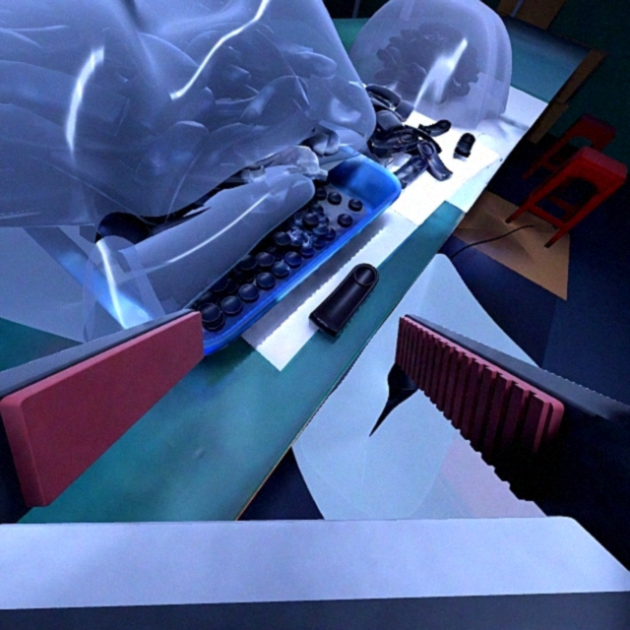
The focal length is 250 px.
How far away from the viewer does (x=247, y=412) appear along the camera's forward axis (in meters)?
0.156

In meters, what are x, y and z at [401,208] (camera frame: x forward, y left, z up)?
(0.300, -0.105, 0.130)

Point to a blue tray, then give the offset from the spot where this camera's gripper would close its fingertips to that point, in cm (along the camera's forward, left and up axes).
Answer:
(363,188), offset (15.8, -6.3, 15.2)

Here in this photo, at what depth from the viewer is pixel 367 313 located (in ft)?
0.701

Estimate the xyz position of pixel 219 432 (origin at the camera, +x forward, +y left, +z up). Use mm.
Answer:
(148, 58, -71)

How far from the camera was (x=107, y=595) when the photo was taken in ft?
0.052

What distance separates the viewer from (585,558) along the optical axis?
0.062 feet

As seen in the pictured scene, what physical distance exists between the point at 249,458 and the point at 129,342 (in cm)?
11.1

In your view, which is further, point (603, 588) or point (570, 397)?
point (570, 397)

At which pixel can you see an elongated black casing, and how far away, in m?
(359, 281), 0.219 m

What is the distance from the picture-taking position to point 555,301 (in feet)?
4.694

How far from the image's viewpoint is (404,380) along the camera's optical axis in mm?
294

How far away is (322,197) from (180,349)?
0.237 metres

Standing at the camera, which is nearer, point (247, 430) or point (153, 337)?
point (153, 337)

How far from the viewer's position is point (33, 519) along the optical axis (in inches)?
4.58

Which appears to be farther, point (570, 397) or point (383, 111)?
point (383, 111)

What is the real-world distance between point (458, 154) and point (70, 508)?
568 mm

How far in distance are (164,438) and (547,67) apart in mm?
1794

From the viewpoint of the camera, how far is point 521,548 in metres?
0.019
